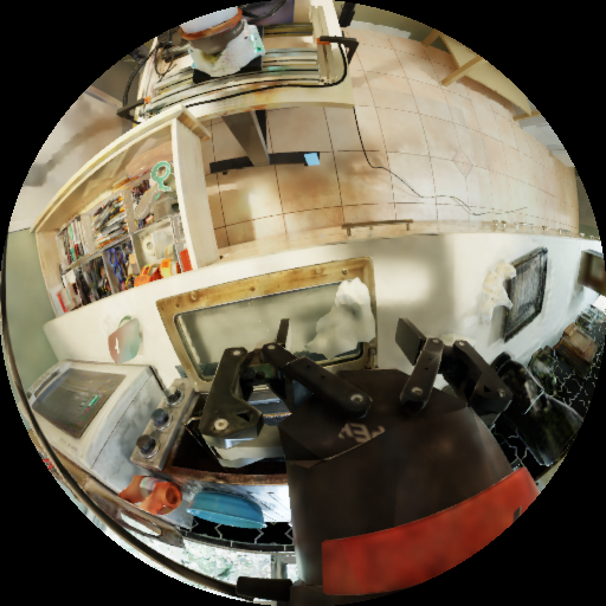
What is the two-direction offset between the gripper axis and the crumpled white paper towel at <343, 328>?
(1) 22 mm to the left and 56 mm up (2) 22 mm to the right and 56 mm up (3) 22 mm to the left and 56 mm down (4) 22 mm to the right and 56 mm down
4

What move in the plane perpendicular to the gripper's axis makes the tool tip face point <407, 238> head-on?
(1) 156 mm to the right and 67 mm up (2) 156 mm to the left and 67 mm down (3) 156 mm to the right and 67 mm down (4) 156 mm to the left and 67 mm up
1

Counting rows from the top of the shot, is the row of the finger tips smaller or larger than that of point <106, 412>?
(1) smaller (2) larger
1

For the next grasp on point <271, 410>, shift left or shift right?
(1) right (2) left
2

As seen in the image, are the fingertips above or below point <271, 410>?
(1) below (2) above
2

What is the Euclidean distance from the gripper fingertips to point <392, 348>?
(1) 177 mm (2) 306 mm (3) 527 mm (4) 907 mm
2

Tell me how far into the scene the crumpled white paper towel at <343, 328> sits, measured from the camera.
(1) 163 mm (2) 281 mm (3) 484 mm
2

